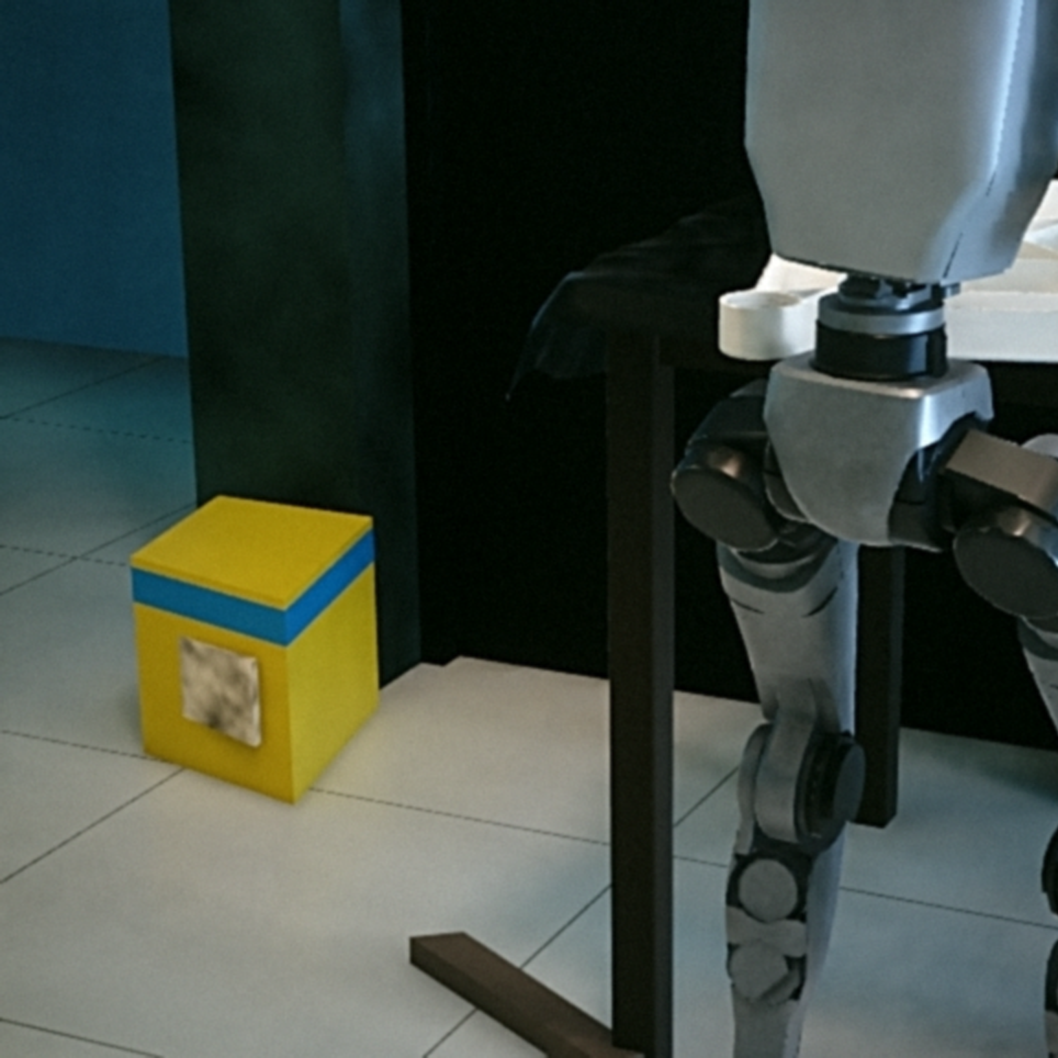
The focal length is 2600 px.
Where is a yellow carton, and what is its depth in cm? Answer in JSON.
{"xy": [269, 636], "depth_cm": 288.9}
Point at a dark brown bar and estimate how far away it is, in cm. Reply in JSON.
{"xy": [495, 985], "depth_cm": 246.2}
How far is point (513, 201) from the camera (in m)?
3.171
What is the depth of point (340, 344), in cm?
312.2
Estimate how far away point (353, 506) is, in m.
3.180
